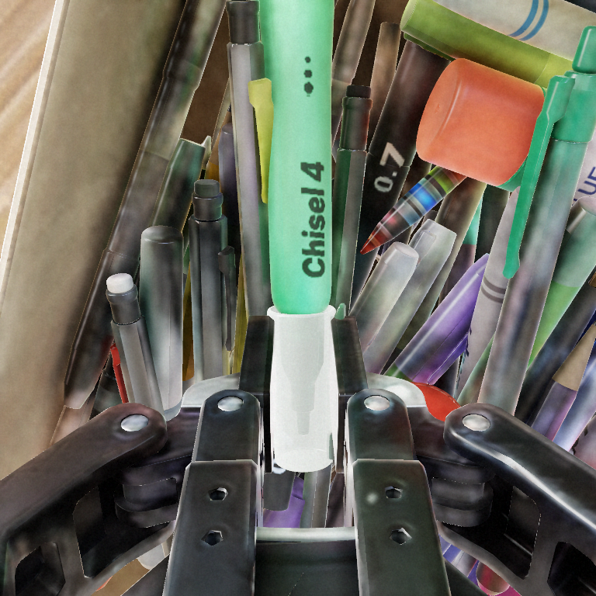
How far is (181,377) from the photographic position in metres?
0.190

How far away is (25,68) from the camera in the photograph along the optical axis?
22.7 centimetres

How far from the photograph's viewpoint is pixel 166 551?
211 millimetres

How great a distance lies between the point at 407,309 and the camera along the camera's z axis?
19.1 centimetres

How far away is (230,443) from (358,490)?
2.7cm

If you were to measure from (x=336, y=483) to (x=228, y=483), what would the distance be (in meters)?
0.118

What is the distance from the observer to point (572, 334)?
0.178 meters

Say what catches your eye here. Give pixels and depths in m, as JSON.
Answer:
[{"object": "pen", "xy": [569, 104], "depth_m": 0.137}]

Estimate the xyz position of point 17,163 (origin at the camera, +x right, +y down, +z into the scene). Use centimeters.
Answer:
(-9.9, -4.7, 23.5)

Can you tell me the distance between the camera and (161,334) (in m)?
0.177

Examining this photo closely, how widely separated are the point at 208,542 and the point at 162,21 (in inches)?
5.08

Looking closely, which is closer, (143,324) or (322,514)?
(143,324)

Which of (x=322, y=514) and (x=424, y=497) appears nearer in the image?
(x=424, y=497)

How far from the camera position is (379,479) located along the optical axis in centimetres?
10.7

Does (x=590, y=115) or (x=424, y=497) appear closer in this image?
(x=424, y=497)

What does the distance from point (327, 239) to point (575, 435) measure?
0.289ft

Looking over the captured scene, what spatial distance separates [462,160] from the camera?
16.1 cm

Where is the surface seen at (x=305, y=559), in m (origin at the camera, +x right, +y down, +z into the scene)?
(0.001, 0.040, 0.102)
